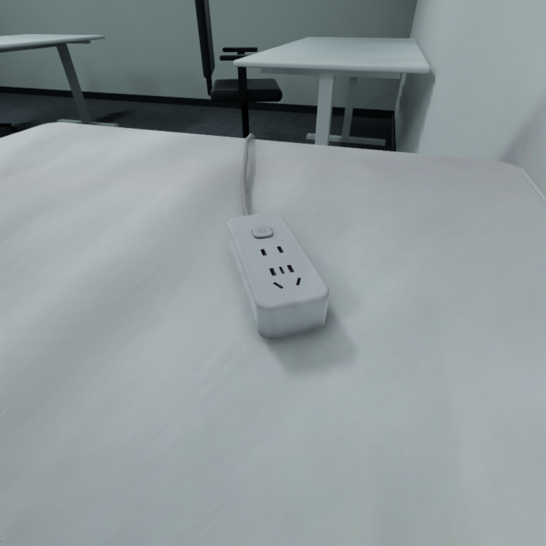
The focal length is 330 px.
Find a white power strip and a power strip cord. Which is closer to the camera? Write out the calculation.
White power strip: pixel (276, 303), depth ≈ 20.1 cm
Power strip cord: pixel (244, 185), depth ≈ 37.7 cm
Compare the depths: 20.1 < 37.7
Closer to the camera: white power strip
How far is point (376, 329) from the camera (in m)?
0.23
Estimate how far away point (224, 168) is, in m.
0.45
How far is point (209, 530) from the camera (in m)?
0.14
